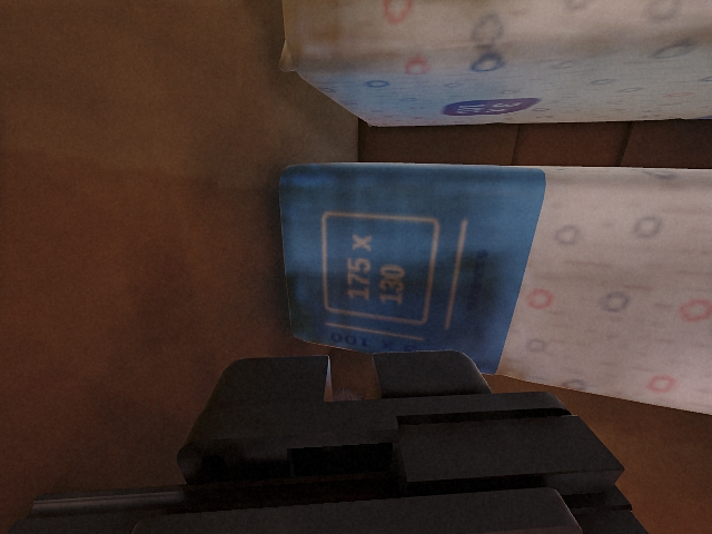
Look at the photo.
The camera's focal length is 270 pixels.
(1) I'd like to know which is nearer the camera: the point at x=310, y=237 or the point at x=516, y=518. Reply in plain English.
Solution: Comparing how far the point at x=310, y=237 and the point at x=516, y=518 are from the camera, the nearer is the point at x=516, y=518.
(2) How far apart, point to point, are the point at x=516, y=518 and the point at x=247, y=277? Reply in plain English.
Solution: distance from the point at x=516, y=518 to the point at x=247, y=277 is roughly 3.7 inches
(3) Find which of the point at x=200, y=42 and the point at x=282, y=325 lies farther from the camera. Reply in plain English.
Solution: Looking at the point at x=200, y=42 and the point at x=282, y=325, the one further back is the point at x=282, y=325.
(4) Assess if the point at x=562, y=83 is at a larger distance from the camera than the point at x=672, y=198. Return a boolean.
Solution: true
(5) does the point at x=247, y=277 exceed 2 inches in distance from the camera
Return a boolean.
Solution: true
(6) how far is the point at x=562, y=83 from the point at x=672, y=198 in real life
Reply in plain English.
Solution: From the point at x=672, y=198 to the point at x=562, y=83 it is 2.2 inches.
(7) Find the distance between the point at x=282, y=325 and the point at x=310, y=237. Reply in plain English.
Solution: Between the point at x=282, y=325 and the point at x=310, y=237, the distance is 1.9 inches.
